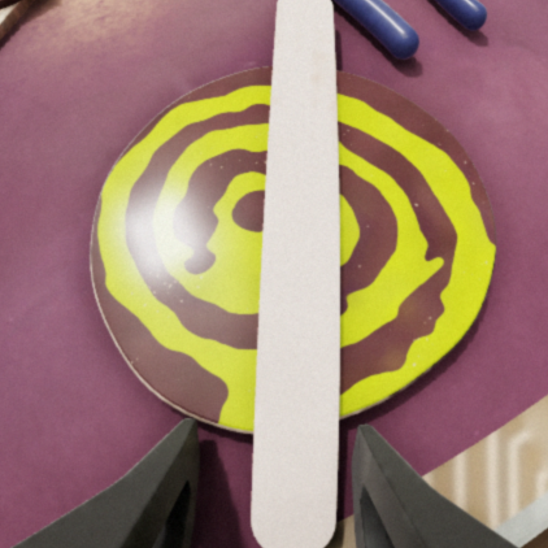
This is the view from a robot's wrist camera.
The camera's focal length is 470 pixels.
**Question:** please estimate depth for the blue handled pliers at (378, 14)
Use inches. Round it. Answer in a sentence.
**Answer:** The camera sees the blue handled pliers at (378, 14) at a depth of 6 in.

**Question:** Work out how far the white nail file at (305, 72) is from the camera's viewpoint. Use inches. Round it. Answer in a sentence.
**Answer:** Looking through the camera, the white nail file at (305, 72) is about 5 in away.

**Question:** How far off is pixel (366, 92) from whoever took this picture? Use inches. Round it. Answer in a sentence.
**Answer:** Along the camera's viewing axis, pixel (366, 92) is 5 in out.

**Question:** Please tell me the depth of pixel (164, 429) as seen from the camera. Use inches. Round it. Answer in a sentence.
**Answer:** From where the picture was taken, pixel (164, 429) is about 5 in away.

